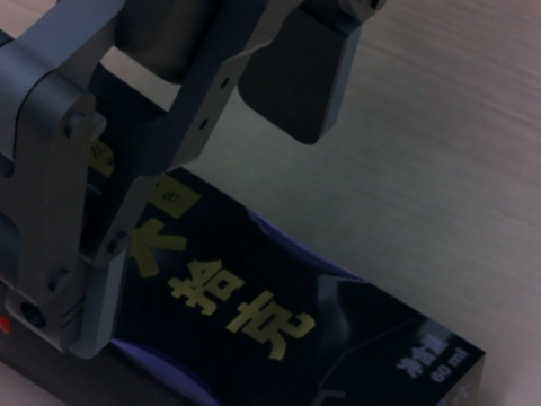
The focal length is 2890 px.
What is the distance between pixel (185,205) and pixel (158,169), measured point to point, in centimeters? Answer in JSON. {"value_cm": 11.9}
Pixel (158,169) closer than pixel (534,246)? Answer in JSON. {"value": true}
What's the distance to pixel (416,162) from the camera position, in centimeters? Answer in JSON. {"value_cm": 70.2}
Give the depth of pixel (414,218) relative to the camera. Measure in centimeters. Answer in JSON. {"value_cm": 69.0}
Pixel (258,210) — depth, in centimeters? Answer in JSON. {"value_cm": 68.8}
